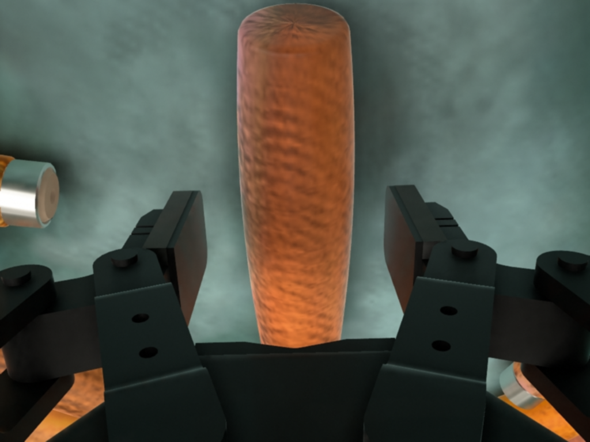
gripper translation to the surface at <388, 305>	34 mm right; 49 mm down; 40 mm forward
required gripper move to reach the surface at <420, 151>	35 mm right; 15 mm up; 19 mm forward
the surface at <4, 73> target offset from the jaw tips	72 mm left; 39 mm up; 8 mm forward
